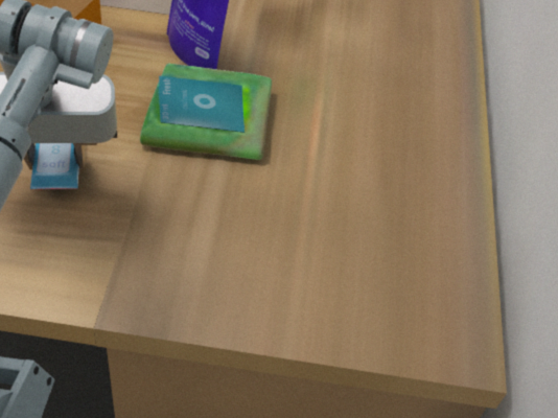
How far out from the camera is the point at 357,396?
0.935m

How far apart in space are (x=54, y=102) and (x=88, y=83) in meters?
0.159

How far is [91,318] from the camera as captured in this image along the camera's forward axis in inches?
34.90

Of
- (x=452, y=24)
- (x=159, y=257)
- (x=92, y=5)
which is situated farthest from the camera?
(x=452, y=24)

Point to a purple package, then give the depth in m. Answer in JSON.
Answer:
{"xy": [206, 0], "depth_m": 1.091}

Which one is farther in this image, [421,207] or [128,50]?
[128,50]

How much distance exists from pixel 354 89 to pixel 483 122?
190 millimetres

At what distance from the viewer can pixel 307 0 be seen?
129.0 cm

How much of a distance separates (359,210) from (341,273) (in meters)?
0.102

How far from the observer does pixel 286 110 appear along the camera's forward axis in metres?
1.125

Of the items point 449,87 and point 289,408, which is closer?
point 289,408

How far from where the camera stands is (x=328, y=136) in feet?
3.611

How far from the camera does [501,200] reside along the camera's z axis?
42.11 inches

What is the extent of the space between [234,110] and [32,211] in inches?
11.37

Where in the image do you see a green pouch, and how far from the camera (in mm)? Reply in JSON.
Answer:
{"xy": [213, 111], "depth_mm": 1061}

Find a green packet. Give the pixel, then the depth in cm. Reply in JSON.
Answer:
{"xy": [164, 139], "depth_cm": 103.5}

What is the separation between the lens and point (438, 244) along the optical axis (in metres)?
1.001

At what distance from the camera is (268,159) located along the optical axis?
1.062m

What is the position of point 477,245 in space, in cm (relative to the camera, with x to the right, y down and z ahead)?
(24.7, 4.5, 100.6)

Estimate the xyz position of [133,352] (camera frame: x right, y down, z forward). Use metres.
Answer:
(-0.165, 0.163, 0.919)
